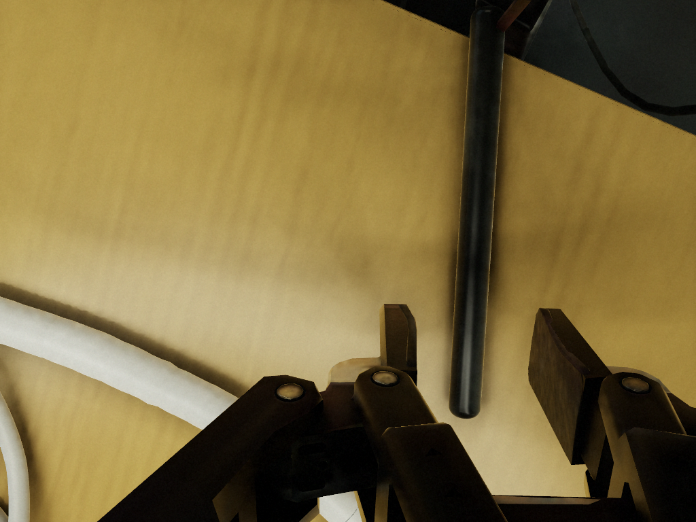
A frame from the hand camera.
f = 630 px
Query: Depth to the curved thick white rope located at <193, 404>, please.
1: 0.192 m
2: 0.301 m
3: 0.123 m
Result: 1: 0.192 m
Query: Depth to the point at <194, 505>, please.
1: 0.150 m
2: 0.089 m
3: 0.053 m
Result: 2: 0.089 m
Query: Depth to the thin black rod located at <472, 257>, please.
1: 0.132 m
2: 0.381 m
3: 0.188 m
4: 0.268 m
Result: 3: 0.188 m
Query: Depth to the point at <300, 431>, please.
1: 0.112 m
2: 0.072 m
Result: 1: 0.112 m
Query: Depth to the point at <345, 74>, please.
1: 0.133 m
2: 0.276 m
3: 0.191 m
Result: 3: 0.191 m
Query: Depth to the point at <455, 204>, please.
1: 0.196 m
2: 0.101 m
Result: 1: 0.196 m
Query: What distance separates the point at <607, 289> from the camera?
1: 0.384 m
2: 0.198 m
3: 0.745 m
Result: 2: 0.198 m
